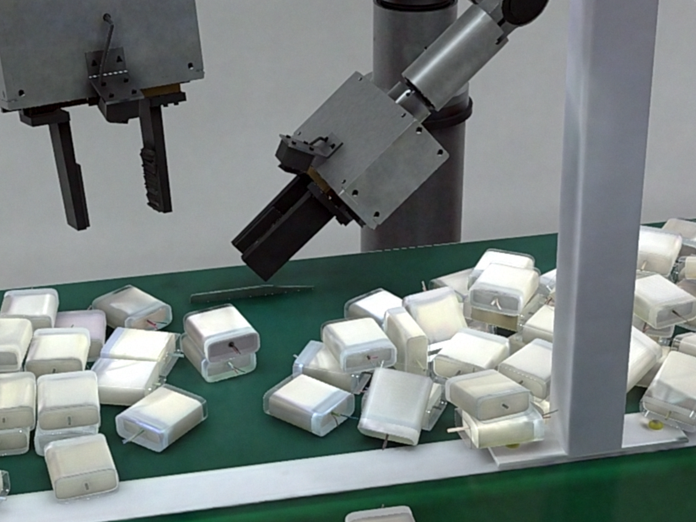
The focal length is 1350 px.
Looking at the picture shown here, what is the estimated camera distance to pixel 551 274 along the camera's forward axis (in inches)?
42.44

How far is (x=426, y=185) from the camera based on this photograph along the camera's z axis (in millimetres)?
1649

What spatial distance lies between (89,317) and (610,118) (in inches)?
17.90

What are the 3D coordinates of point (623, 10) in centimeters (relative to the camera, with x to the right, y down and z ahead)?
(15.6, -14.2, 77.5)

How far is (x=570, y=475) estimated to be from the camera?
897mm

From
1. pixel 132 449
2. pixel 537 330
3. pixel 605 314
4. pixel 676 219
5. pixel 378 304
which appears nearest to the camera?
pixel 605 314

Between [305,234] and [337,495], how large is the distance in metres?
0.277

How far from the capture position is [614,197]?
82.8 centimetres

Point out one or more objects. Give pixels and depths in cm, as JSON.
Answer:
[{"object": "stand pole", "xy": [612, 231], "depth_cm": 83.8}, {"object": "white rounded block", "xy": [381, 419], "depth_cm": 92.2}, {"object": "long thin strip", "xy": [256, 292], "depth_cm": 112.2}]

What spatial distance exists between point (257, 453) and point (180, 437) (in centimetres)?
5.9

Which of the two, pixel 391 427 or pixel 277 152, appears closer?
pixel 391 427

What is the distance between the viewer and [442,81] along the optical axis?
1077 mm

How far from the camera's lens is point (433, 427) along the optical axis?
3.109 feet

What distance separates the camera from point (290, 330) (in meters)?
1.070

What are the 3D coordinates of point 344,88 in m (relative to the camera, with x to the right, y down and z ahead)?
(-0.003, -0.145, 1.142)

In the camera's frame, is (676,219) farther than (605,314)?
Yes

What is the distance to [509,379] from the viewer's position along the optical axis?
0.931 metres

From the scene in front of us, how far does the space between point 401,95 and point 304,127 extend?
0.103 m
